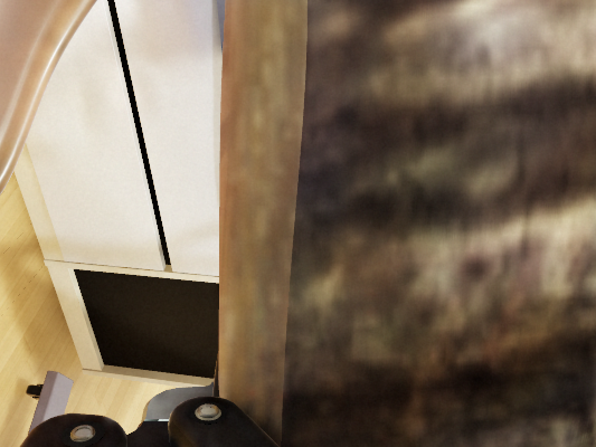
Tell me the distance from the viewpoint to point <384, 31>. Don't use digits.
One hundred ten millimetres.

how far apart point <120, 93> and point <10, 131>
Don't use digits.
Six hundred eighty-four millimetres.

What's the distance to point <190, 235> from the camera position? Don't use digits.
One thousand four hundred seventy-two millimetres.

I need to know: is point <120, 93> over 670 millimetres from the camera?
Yes.

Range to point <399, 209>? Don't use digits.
One hundred nine millimetres.

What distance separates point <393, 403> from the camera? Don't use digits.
One hundred twelve millimetres.

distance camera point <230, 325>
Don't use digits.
One hundred twenty millimetres.

